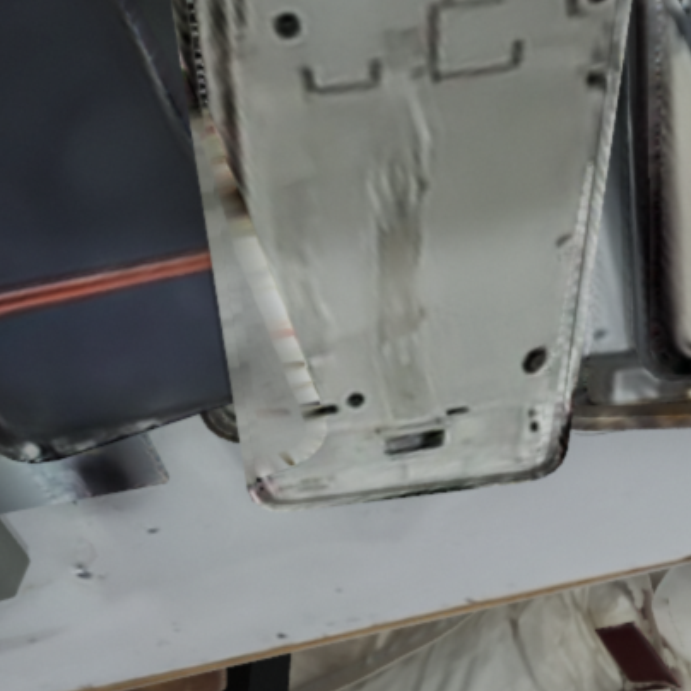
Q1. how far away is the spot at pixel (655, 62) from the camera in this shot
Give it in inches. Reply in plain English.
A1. The estimated depth of the spot at pixel (655, 62) from the camera is 5.8 inches.

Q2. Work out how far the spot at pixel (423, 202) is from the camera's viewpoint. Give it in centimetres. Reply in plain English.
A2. The spot at pixel (423, 202) has a depth from the camera of 15.3 centimetres.

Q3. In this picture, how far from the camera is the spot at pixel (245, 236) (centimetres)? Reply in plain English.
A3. The distance between the lens and the spot at pixel (245, 236) is 15.3 centimetres.

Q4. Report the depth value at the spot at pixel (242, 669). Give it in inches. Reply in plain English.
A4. Measured from the camera, the spot at pixel (242, 669) is 21.1 inches away.

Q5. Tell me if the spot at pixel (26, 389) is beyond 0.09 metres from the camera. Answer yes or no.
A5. Yes.

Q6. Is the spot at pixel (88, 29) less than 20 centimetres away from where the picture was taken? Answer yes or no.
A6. Yes.

